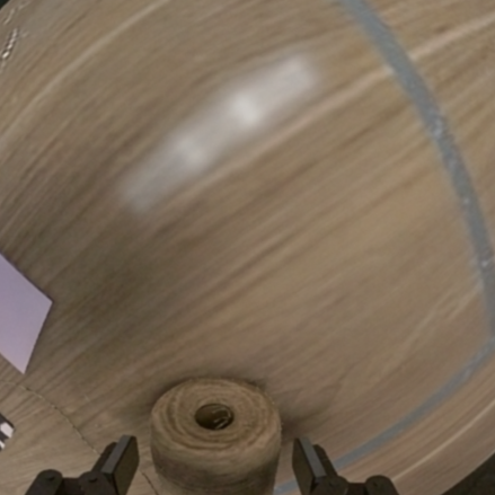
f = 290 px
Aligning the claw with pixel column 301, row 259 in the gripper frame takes 5 cm right and 11 cm up.
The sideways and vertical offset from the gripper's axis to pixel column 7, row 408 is 19 cm left and 3 cm down.
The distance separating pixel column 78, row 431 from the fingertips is 13 cm.
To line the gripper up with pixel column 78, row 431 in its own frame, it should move 11 cm left and 3 cm down.
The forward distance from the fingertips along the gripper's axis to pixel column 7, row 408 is 5 cm.
